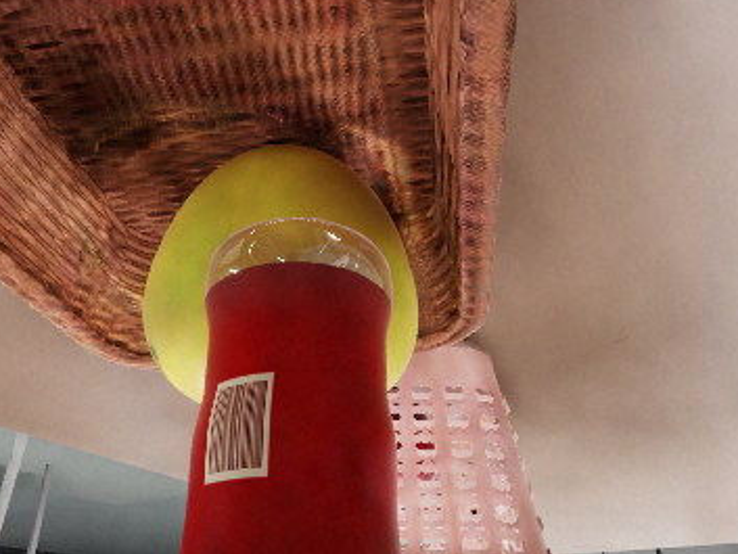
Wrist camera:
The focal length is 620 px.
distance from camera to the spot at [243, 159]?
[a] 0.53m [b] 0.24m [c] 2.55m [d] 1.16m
[b] 0.24m
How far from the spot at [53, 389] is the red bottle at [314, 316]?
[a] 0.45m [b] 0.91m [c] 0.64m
[a] 0.45m
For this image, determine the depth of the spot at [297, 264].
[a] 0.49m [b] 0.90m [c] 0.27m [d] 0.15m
[d] 0.15m
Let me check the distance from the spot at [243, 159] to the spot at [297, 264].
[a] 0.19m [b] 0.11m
[b] 0.11m
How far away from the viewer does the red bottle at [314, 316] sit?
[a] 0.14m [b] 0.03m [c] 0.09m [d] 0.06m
[a] 0.14m
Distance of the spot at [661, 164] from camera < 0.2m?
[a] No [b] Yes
[a] No
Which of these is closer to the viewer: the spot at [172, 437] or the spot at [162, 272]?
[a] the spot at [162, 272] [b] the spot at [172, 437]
[a] the spot at [162, 272]
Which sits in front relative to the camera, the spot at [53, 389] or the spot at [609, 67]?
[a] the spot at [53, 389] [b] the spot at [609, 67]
[b] the spot at [609, 67]
